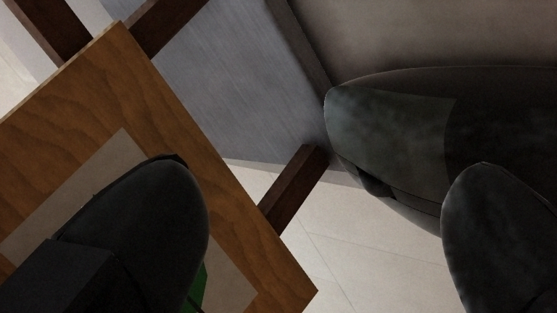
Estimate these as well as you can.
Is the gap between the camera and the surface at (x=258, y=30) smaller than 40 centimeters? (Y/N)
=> Y
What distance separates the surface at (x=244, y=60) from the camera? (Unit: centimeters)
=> 24.7
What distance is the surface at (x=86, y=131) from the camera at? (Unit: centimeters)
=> 16.8
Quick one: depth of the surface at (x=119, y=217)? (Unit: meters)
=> 0.104
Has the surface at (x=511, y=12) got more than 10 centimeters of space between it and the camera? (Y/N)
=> Y
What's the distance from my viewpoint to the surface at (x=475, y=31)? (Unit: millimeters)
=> 192
